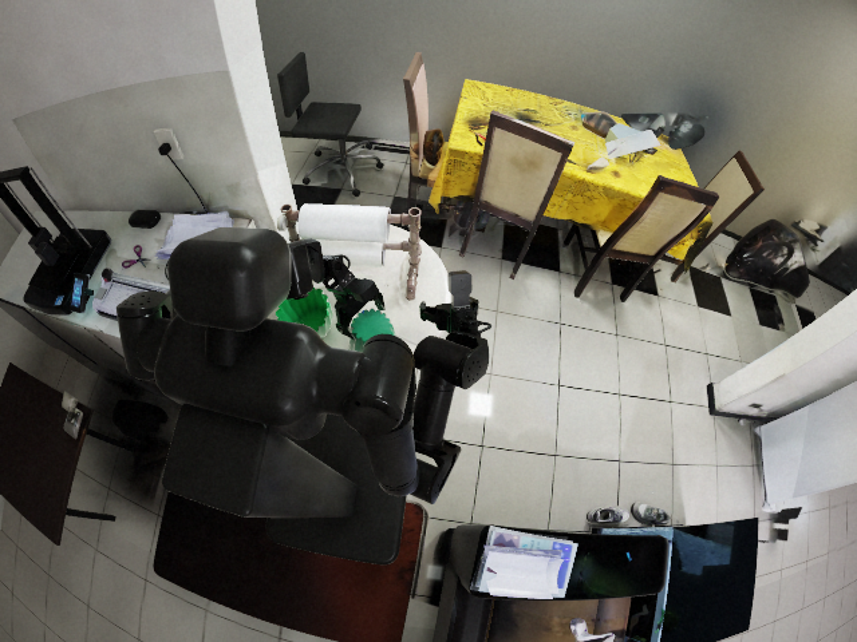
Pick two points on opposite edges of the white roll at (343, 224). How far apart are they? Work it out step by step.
Real size: about 9.6 cm
Edges: (343, 240), (345, 204)
Apparent size = sqrt((345 - 343)^2 + (240 - 204)^2) = 36 px
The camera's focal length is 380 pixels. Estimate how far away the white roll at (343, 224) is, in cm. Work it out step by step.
Distance = focal length * real size / apparent size = 380 * 9.6 / 36 = 101.3 cm
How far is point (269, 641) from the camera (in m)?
1.273
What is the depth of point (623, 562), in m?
0.988
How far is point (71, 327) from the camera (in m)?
0.941
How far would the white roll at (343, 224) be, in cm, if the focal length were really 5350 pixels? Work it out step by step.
Distance = focal length * real size / apparent size = 5350 * 9.6 / 36 = 1426.7 cm
